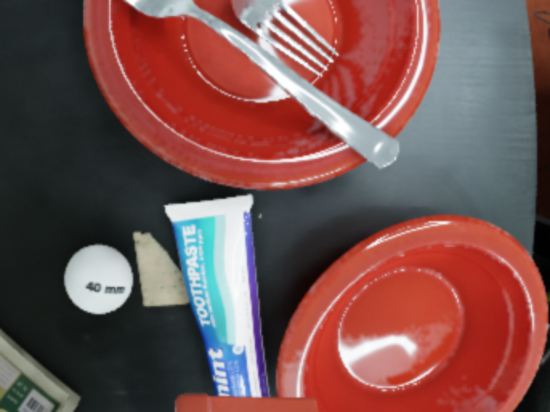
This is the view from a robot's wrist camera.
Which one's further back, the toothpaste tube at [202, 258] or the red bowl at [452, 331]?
the red bowl
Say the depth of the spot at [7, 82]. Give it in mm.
235 mm
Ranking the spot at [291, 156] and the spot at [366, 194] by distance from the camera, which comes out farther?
the spot at [366, 194]
